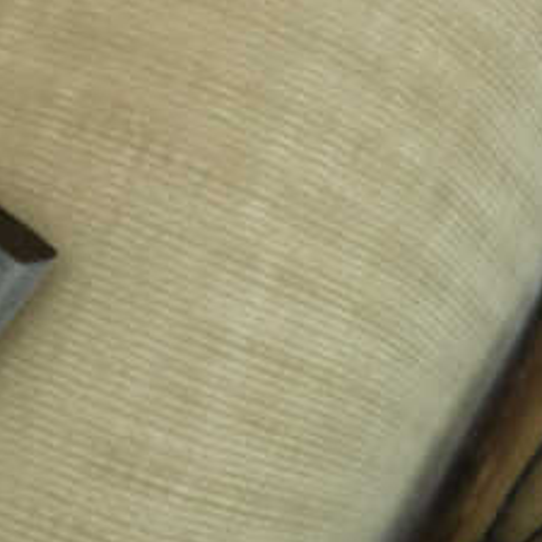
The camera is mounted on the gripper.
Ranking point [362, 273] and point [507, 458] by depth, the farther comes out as point [507, 458].
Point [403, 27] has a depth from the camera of 34.8 cm.
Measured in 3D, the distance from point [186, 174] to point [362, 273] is 7.2 cm.
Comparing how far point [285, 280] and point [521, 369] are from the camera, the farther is point [521, 369].
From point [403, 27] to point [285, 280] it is 9.2 cm.
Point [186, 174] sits 32.8 cm from the camera.
